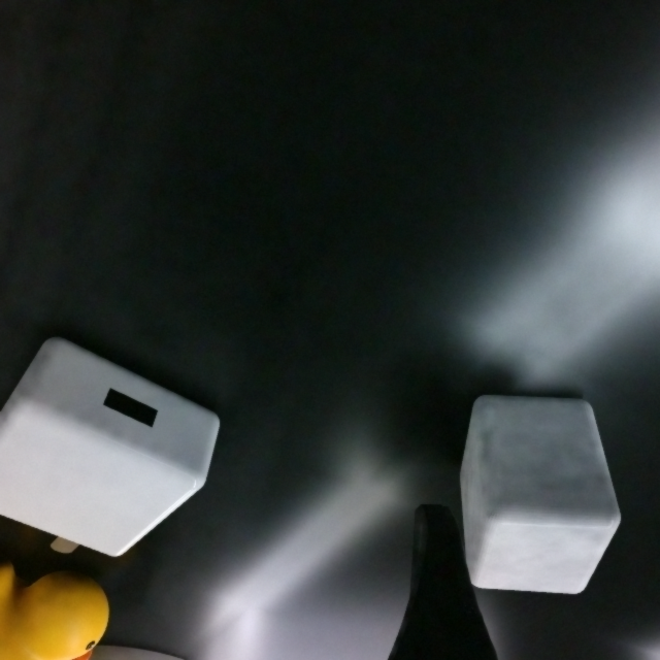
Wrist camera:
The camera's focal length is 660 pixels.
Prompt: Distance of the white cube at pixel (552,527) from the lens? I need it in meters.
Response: Around 0.133 meters.

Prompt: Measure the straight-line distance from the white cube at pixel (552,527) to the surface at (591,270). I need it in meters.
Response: Around 0.052 meters.

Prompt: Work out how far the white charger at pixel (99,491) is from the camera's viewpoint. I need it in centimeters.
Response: Around 15.8 centimeters.

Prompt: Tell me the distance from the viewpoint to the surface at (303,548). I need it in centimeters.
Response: Around 21.9 centimeters.

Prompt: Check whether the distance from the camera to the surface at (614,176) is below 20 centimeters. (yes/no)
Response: Yes.

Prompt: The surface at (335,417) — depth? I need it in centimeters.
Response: Around 16.9 centimeters.

